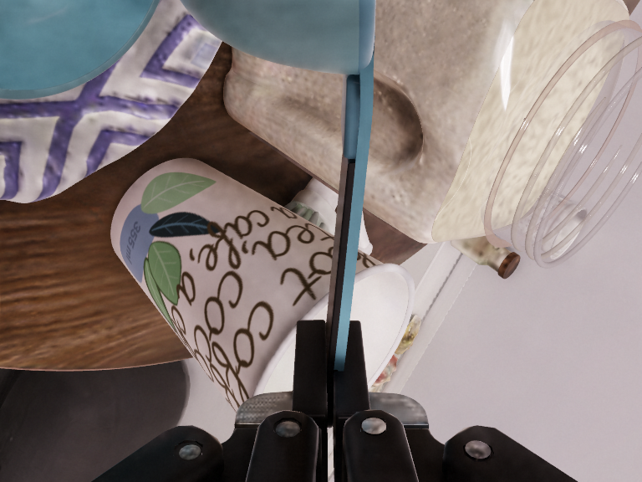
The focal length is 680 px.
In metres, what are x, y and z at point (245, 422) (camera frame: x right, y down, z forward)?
(-0.015, 0.037, 0.138)

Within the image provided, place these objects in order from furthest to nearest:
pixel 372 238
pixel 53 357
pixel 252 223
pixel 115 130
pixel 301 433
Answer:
pixel 372 238 → pixel 53 357 → pixel 252 223 → pixel 115 130 → pixel 301 433

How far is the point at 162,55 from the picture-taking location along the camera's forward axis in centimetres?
23.3

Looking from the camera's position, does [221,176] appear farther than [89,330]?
No

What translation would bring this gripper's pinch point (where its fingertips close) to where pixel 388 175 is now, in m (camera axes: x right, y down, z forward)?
(0.022, -0.052, 0.071)

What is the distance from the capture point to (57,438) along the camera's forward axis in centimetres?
116.4

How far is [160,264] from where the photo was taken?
0.876 feet

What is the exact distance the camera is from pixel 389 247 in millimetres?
500

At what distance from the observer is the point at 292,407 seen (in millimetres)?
138

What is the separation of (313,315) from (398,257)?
30.5cm

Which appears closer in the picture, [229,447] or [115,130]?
[229,447]

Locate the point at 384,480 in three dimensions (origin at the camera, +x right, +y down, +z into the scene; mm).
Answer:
(11, 41, 116)

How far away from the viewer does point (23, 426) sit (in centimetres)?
118.7

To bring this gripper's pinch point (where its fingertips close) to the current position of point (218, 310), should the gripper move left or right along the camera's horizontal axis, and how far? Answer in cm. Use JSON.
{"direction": "left", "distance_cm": 3.9}

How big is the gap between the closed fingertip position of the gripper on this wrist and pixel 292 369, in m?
0.131

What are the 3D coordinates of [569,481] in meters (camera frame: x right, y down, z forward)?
(0.043, 0.041, 0.116)

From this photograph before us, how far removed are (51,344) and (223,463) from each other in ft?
0.692

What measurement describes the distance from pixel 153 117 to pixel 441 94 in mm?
97

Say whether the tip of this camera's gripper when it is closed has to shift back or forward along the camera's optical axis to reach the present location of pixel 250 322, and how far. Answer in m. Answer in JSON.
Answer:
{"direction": "forward", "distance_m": 0.060}

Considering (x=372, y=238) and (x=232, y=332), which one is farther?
(x=372, y=238)

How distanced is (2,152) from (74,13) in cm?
4.9

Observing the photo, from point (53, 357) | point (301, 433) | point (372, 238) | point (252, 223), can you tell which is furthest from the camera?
point (372, 238)

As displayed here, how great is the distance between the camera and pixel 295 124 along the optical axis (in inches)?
10.56

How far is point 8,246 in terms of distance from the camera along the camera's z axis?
0.263 metres

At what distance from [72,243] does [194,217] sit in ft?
0.192

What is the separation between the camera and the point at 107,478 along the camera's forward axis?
117 millimetres

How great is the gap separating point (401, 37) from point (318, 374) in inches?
4.89
